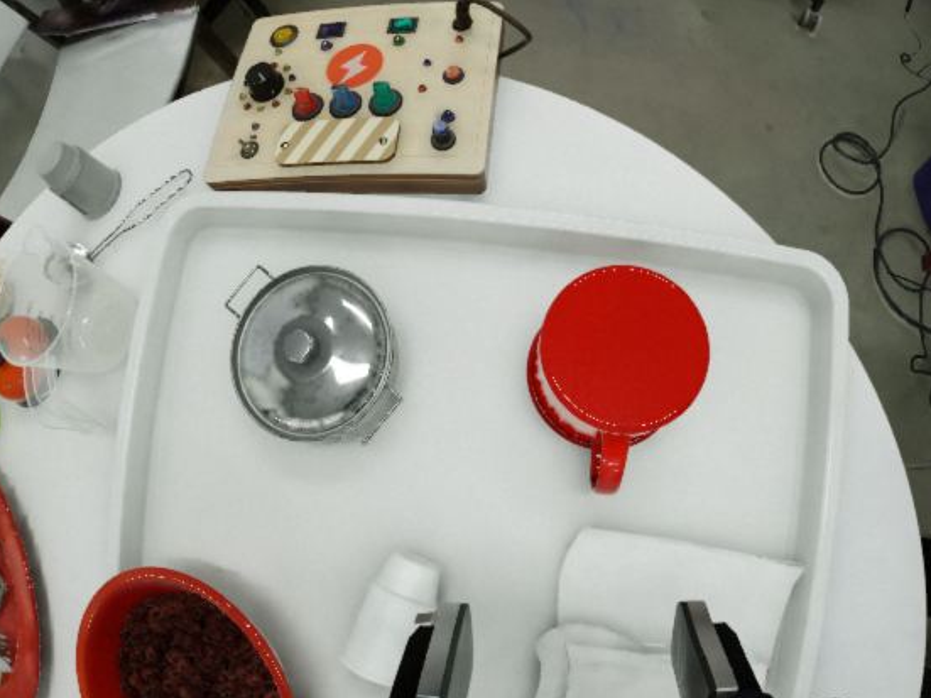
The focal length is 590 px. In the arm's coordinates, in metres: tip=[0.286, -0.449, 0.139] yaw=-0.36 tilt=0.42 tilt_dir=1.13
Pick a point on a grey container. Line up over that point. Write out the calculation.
Grey container: pixel (63, 161)
Going straight down, the gripper lands at: (550, 542)
Offset right in the picture ≈ -0.345 m
Offset up in the picture ≈ 0.242 m
Picture right, in the arm's axes = (cos(yaw), sin(yaw)) = (cos(-0.36), sin(-0.36)) = (0.936, -0.352)
Picture up, in the arm's axes = (-sin(yaw), cos(yaw)) = (0.352, 0.936)
Move = offset right · picture right + offset up · picture up = -0.345 · (0.936, -0.352) + 0.242 · (0.352, 0.936) = (-0.238, 0.348) m
Target = tip + move = (0.286, -0.449) + (-0.238, 0.348) = (0.048, -0.101) m
Distance to move = √((-0.238)² + 0.348²) = 0.422 m
Lined up to begin with (within 0.02 m)? 0.422 ≥ 0.02, so no
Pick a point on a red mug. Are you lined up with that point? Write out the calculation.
Red mug: pixel (619, 370)
Going straight down, the gripper lands at: (550, 542)
Offset right in the picture ≈ 0.027 m
Offset up in the picture ≈ 0.086 m
Picture right, in the arm's axes = (cos(yaw), sin(yaw)) = (cos(-0.36), sin(-0.36)) = (0.936, -0.352)
Picture up, in the arm's axes = (-sin(yaw), cos(yaw)) = (0.352, 0.936)
Move = offset right · picture right + offset up · picture up = 0.027 · (0.936, -0.352) + 0.086 · (0.352, 0.936) = (0.056, 0.071) m
Target = tip + move = (0.286, -0.449) + (0.056, 0.071) = (0.342, -0.378) m
Distance to move = √(0.056² + 0.071²) = 0.090 m
Lined up (within 0.02 m)? 0.090 ≥ 0.02, so no
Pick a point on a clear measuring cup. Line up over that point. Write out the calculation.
Clear measuring cup: pixel (71, 306)
Going straight down, the gripper lands at: (550, 542)
Offset right in the picture ≈ -0.279 m
Offset up in the picture ≈ 0.125 m
Picture right, in the arm's axes = (cos(yaw), sin(yaw)) = (cos(-0.36), sin(-0.36)) = (0.936, -0.352)
Picture up, in the arm's axes = (-sin(yaw), cos(yaw)) = (0.352, 0.936)
Move = offset right · picture right + offset up · picture up = -0.279 · (0.936, -0.352) + 0.125 · (0.352, 0.936) = (-0.217, 0.215) m
Target = tip + move = (0.286, -0.449) + (-0.217, 0.215) = (0.069, -0.234) m
Distance to move = √((-0.217)² + 0.215²) = 0.305 m
Lined up to begin with (within 0.02 m)? 0.305 ≥ 0.02, so no
